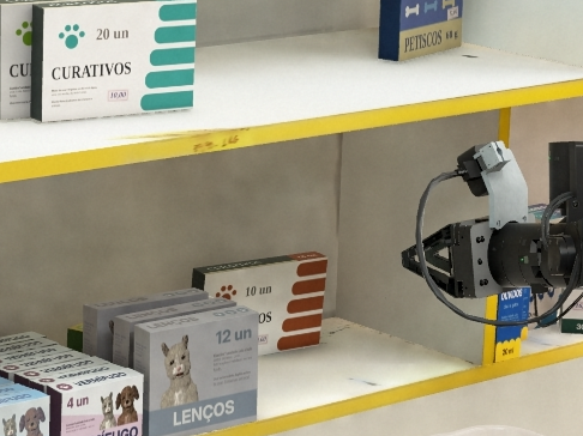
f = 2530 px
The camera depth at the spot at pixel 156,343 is 2.19 metres.
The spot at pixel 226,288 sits 2.43 metres from the camera.
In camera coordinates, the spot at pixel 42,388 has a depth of 2.15 metres.
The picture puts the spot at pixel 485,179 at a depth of 2.22 metres.
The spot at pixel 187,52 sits 2.11 metres from the camera.
